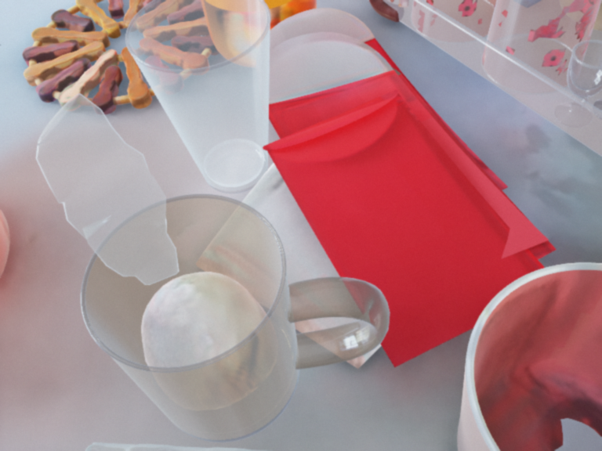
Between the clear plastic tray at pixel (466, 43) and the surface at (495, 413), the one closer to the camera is the surface at (495, 413).
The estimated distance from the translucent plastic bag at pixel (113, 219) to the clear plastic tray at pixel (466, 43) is 28.7 centimeters.
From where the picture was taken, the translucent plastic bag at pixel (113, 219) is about 22.0 centimeters away.
